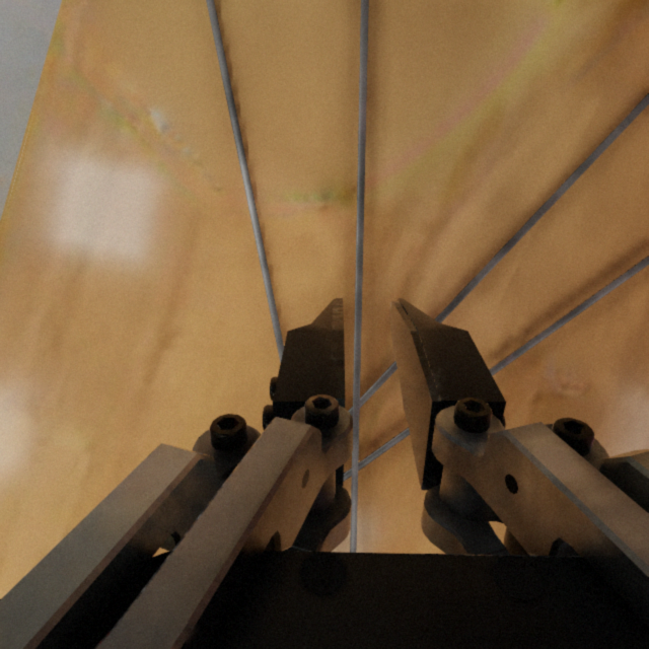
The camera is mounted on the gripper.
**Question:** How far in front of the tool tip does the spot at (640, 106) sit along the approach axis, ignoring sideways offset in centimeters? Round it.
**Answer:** ~4 centimeters

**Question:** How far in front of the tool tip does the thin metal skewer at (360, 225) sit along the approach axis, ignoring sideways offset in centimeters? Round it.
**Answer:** ~3 centimeters

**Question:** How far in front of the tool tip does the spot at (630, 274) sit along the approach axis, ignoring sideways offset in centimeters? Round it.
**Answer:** ~2 centimeters

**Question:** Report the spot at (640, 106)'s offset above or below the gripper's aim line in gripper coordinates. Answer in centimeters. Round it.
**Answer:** up 5 centimeters

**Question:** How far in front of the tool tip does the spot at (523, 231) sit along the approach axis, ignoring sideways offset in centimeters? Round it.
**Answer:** ~3 centimeters

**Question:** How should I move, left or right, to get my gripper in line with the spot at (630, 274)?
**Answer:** right

